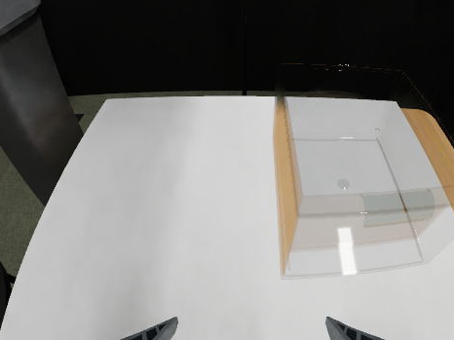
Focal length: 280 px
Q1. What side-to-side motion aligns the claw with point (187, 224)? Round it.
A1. left 3 inches

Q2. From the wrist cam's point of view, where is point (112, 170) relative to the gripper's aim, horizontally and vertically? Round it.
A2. left 7 inches, up 2 inches

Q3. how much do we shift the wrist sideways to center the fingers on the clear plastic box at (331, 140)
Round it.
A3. right 2 inches

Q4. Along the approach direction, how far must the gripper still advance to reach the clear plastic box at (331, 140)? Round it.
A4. 3 inches

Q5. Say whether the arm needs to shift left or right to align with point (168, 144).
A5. left

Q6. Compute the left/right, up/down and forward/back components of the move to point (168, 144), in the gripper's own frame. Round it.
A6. left 4 inches, up 3 inches, forward 10 inches

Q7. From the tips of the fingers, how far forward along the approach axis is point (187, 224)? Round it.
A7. 6 inches

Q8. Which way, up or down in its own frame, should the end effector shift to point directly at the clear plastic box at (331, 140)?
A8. up

